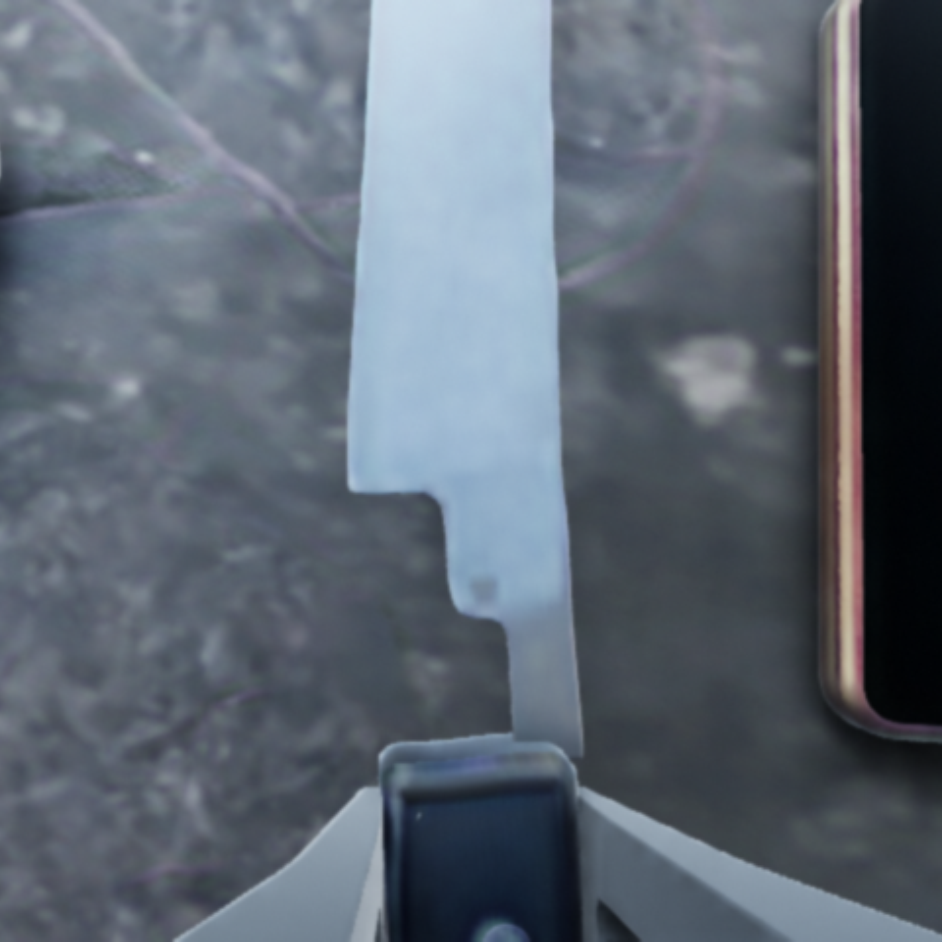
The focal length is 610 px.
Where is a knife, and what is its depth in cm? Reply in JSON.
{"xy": [489, 440], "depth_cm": 9.1}
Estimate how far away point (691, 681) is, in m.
0.139
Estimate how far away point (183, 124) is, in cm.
15.2
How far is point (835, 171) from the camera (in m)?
0.141
